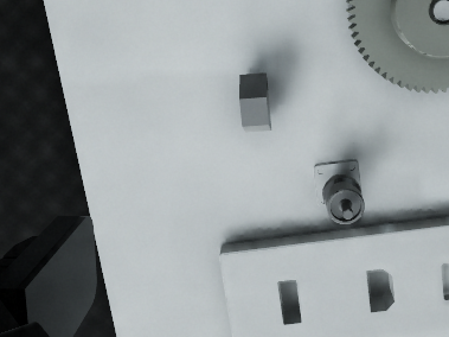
How should I move — left/right, up/down — so the gripper aims at the gray short peg at pixel (254, 110)?

Before approaching the gray short peg at pixel (254, 110), the arm must first move 0.8 cm left and 2.0 cm up.

Do you know how far the fingertips are from the gray stepped cylinder at pixel (334, 190)?

Measured at the fingertips, my distance to the gray stepped cylinder at pixel (334, 190) is 7.1 cm.

Along the approach direction, how far is the gray short peg at pixel (254, 110) past the fingertips?

Moving straight along its axis, the tool tip reaches the level of the gray short peg at pixel (254, 110) after 6.5 cm.

Would the tool's pointing direction hit within 2 cm of the spot at pixel (322, 35)? Write 1 for yes and 0 for no.

0

